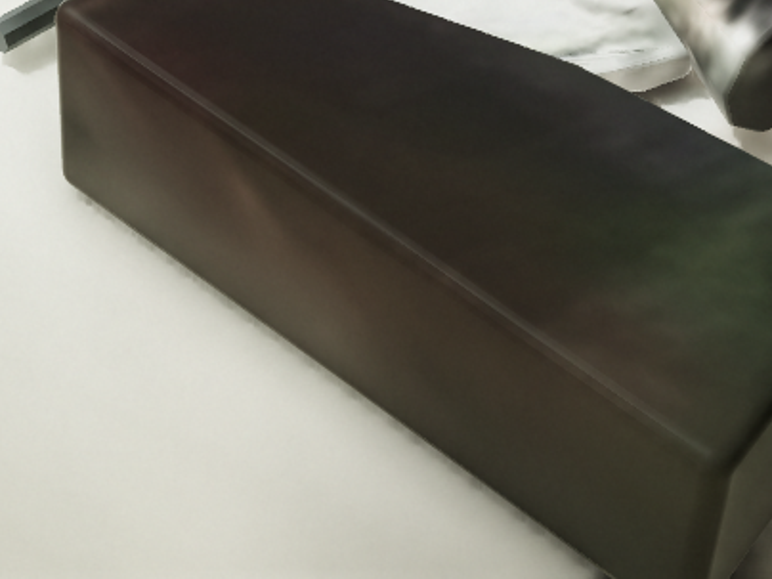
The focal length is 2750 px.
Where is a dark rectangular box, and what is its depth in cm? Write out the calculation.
Pixel: (457, 232)
Edges: (359, 393), (537, 51)
Size in the image = √((537 − 359)² + (393 − 51)²) = 386 px
True size ≈ 6.9 cm
Depth = focal length × true size ÷ size in the image = 2750 × 6.9 ÷ 386 = 49.2 cm
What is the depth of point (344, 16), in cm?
50.2
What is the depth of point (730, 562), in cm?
46.8
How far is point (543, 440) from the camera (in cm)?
46.3
